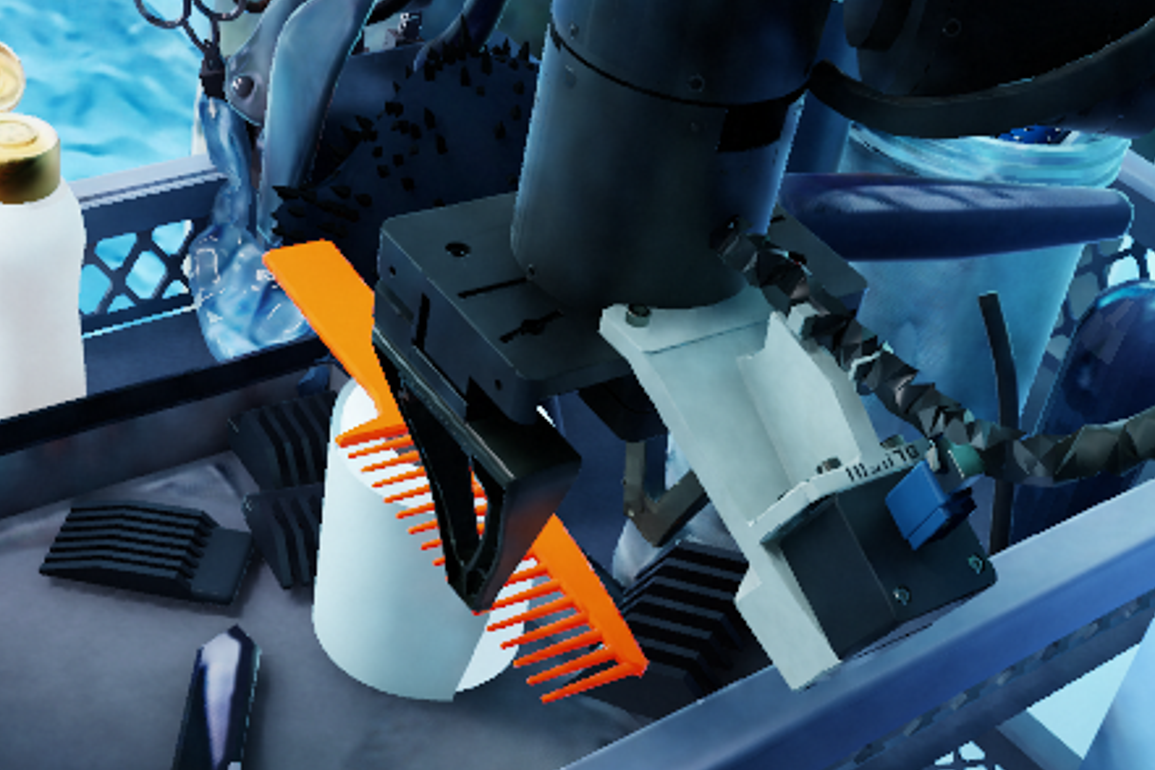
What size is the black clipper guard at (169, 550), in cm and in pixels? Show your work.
True size ≈ 6.2 cm
Opposite edges: (60, 531), (248, 565)
Size in pixels = √((248 - 60)² + (565 - 531)²) = 191 px
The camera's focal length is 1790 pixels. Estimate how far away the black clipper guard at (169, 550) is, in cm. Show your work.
Depth = focal length · true size / size in pixels = 1790 · 6.2 / 191 = 58.1 cm
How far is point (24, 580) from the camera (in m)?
0.57
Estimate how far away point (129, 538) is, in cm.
58.1
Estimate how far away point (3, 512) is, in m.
0.59
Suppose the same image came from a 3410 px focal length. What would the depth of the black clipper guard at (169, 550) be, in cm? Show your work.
Depth = focal length · true size / size in pixels = 3410 · 6.2 / 191 = 110.7 cm
